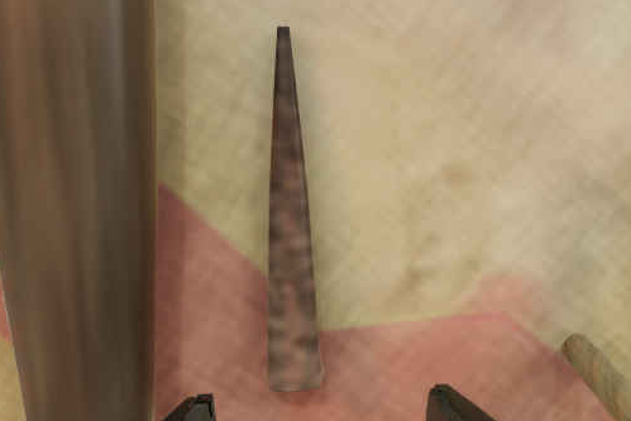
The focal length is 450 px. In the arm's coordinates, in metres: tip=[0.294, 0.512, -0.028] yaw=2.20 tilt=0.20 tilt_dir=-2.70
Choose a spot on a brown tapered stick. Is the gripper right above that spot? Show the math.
Brown tapered stick: pixel (294, 302)
Spot straight below the gripper: (311, 339)
Error right in the picture ≈ -0.005 m
Error up in the picture ≈ 0.011 m
Picture right, in the arm's axes = (cos(yaw), sin(yaw)) = (cos(2.20), sin(2.20)) = (-0.589, 0.808)
Picture up, in the arm's axes = (-sin(yaw), cos(yaw)) = (-0.808, -0.589)
Move = error right * picture right + error up * picture up = -0.005 * (-0.589, 0.808) + 0.011 * (-0.808, -0.589) = (-0.006, -0.011) m
New position = tip + move = (0.294, 0.512) + (-0.006, -0.011) = (0.288, 0.501) m
Length of the move = sqrt((-0.006)^2 + (-0.011)^2) = 0.013 m
Lined up (within 0.02 m)? 0.013 < 0.02, so yes
